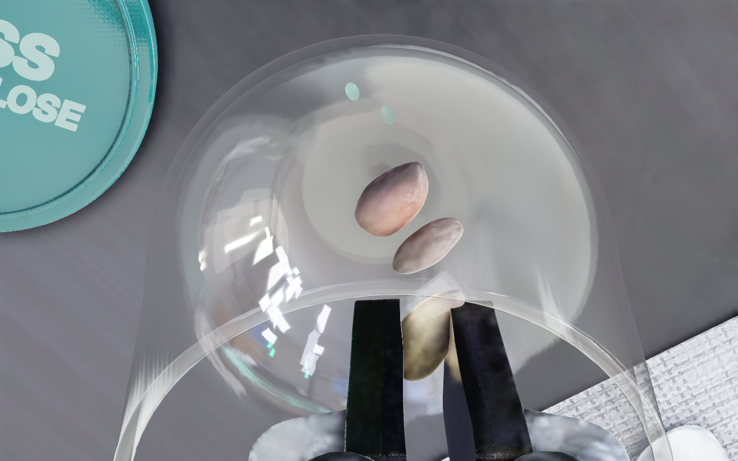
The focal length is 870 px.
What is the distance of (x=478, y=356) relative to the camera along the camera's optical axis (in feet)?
0.39

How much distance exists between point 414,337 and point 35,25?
0.11m

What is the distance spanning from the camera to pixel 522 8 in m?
0.19

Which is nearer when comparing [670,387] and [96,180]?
[96,180]

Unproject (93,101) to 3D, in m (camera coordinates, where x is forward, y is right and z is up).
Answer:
(0.191, -0.061, 0.028)

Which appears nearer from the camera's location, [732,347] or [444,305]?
[444,305]

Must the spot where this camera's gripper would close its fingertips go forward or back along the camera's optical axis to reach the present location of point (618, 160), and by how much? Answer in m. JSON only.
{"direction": "forward", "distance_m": 0.066}

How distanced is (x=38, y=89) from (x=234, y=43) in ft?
0.14

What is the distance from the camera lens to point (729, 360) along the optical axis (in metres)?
0.23

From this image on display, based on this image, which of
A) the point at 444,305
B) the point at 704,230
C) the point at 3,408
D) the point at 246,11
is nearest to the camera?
the point at 444,305

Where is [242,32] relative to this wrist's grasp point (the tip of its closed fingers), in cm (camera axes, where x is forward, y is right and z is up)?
(5.3, -3.6, 6.3)

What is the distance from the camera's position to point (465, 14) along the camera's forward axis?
0.623 ft

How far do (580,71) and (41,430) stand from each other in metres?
0.17

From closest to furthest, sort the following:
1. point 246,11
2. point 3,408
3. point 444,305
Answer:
point 444,305
point 246,11
point 3,408

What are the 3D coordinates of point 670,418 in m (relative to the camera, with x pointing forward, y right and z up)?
(0.236, 0.082, -0.051)

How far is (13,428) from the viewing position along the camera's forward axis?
23.8cm

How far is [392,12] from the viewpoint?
0.622 ft

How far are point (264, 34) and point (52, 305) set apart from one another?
3.53 inches

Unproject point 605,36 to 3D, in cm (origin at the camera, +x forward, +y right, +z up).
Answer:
(19.2, 5.2, 4.3)

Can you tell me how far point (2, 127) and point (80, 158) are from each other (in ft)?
0.06

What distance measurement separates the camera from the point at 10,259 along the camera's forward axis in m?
0.22

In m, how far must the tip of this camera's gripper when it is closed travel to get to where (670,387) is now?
0.12

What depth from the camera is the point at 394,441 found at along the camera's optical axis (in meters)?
0.10

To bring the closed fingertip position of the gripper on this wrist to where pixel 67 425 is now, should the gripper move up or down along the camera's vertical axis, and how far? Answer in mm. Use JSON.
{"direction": "down", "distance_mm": 34}

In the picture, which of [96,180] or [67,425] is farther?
[67,425]

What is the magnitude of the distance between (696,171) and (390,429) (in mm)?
131

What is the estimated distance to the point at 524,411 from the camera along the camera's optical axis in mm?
114
